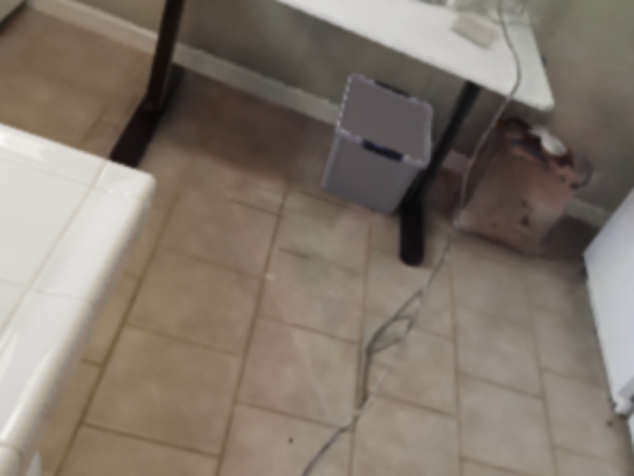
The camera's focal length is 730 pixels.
- depth from camera for the surface at column 16, row 213
No need to be exact. Write numbers in words.
- seventy-three centimetres
- depth from camera for the surface at column 457, row 455
No need to be exact. Write numbers in words.
- one hundred eighty-seven centimetres
- depth from camera for the surface at column 286, row 249
No need to be exact. Write numbers in words.
- two hundred twenty-seven centimetres
- depth from camera for the surface at column 74, row 327
No need to be exact. Write numbers in words.
- sixty-four centimetres
- depth from camera for the surface at column 63, row 273
No need to be exact. Write numbers in words.
- sixty-nine centimetres
- depth from camera for the surface at column 468, row 440
No need to be exact. Write numbers in words.
- one hundred ninety-two centimetres
- How far back from the lens is the surface at column 156, row 327? No need to be exact. Write numbers in words.
- one hundred ninety centimetres
- Not the pixel distance, the real one: how far is the surface at column 16, row 213 from the surface at column 457, row 455? No need to be exact. Write numbers in words.
- one hundred forty-four centimetres
